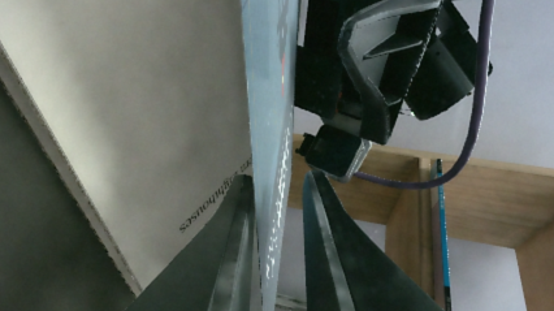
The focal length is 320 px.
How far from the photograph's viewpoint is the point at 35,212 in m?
0.103

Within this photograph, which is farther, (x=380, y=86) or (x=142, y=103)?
(x=380, y=86)

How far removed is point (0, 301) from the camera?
0.094 meters

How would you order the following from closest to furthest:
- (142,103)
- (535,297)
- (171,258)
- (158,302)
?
(158,302) → (142,103) → (171,258) → (535,297)

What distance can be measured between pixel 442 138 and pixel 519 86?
0.460 feet

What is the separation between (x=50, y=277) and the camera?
0.365 ft

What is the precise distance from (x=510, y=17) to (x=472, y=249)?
0.416m

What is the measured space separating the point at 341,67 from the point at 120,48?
0.570 feet

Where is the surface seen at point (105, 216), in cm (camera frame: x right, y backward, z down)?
(-6.2, -11.2, 2.2)

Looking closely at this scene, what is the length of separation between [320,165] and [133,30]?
0.207m

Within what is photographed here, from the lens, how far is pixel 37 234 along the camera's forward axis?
0.342 ft

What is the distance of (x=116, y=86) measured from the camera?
0.101 m

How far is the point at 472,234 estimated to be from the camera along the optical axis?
555 millimetres

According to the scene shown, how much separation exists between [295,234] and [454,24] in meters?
0.525

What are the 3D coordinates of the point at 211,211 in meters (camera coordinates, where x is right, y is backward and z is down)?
(-0.037, -0.174, 0.032)

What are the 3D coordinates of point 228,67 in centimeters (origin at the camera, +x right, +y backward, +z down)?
(-2.3, -14.8, -4.0)

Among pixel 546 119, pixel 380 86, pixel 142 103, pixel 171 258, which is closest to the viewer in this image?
pixel 142 103

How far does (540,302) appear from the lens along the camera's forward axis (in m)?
0.467

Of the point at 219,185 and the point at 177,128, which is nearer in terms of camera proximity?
the point at 177,128

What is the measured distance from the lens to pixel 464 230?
552mm

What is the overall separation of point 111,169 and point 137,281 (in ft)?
0.197

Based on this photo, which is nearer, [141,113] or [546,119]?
[141,113]

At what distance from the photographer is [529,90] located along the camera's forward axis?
1.819ft
